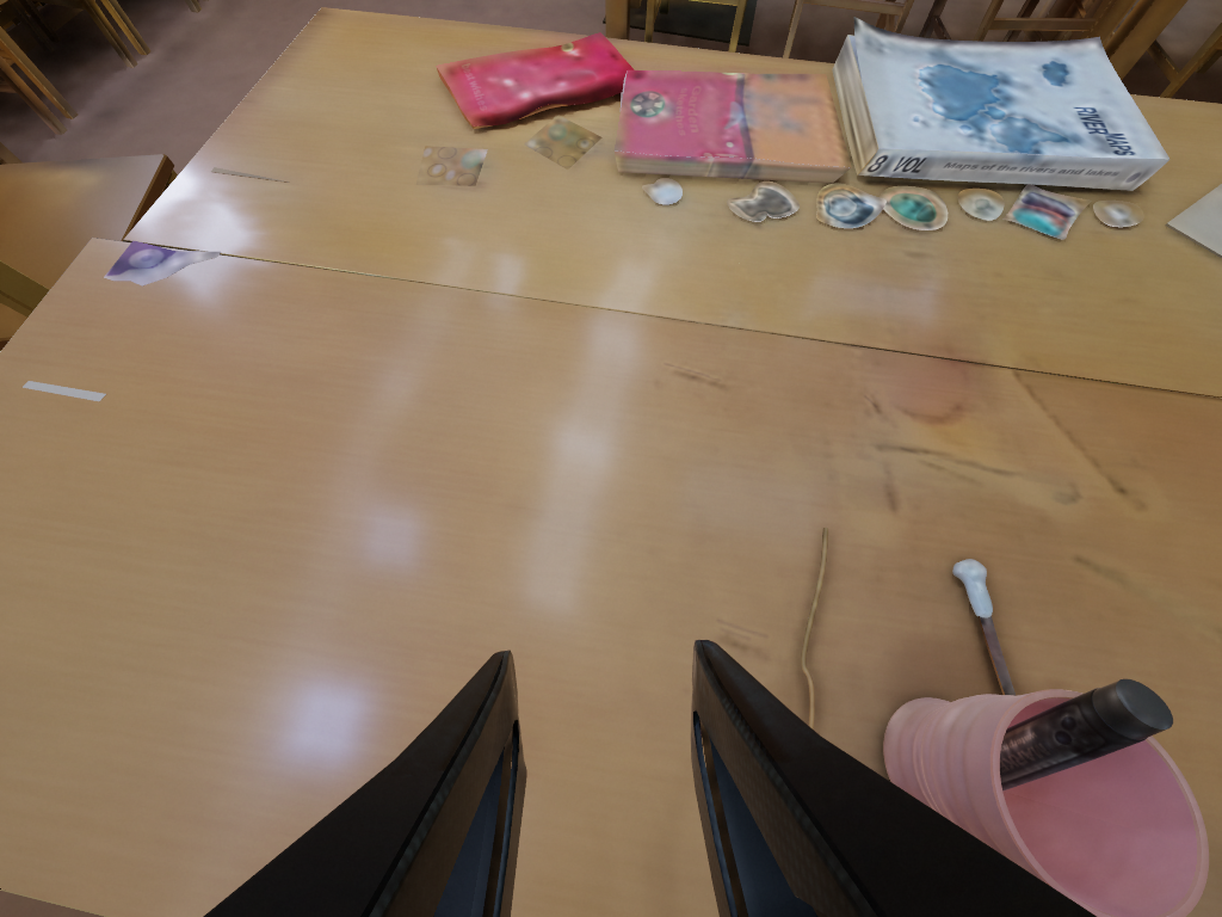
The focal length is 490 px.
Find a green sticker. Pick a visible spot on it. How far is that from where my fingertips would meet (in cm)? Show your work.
Where the fingertips would meet: at (601, 678), depth ≈ 9.4 cm
Green sticker: at (917, 205), depth ≈ 48.6 cm
Ahead = object depth - fingertip depth = 48.6 - 9.4 = 39.2 cm
Right of the fingertips ≈ 30.4 cm
Down from the fingertips ≈ -29.1 cm
Total distance = √(ahead² + right² + down²) = √(39.2² + 30.4² + (-29.1)²) = 57.5 cm
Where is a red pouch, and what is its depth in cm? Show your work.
Location: (569, 75)
Opposite edges: (453, 97), (627, 63)
Apparent size = √((627 - 453)² + (97 - 63)²) = 177 px
Physical size ≈ 20.8 cm
Distance from the camera = focal length × physical size / apparent size = 490 × 20.8 / 177 = 57.6 cm
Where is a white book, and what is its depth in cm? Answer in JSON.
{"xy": [938, 130], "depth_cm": 48.6}
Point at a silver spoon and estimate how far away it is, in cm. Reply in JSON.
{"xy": [983, 603], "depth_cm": 31.1}
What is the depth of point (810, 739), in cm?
6.0
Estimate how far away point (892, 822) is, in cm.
4.6
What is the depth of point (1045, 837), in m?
0.233
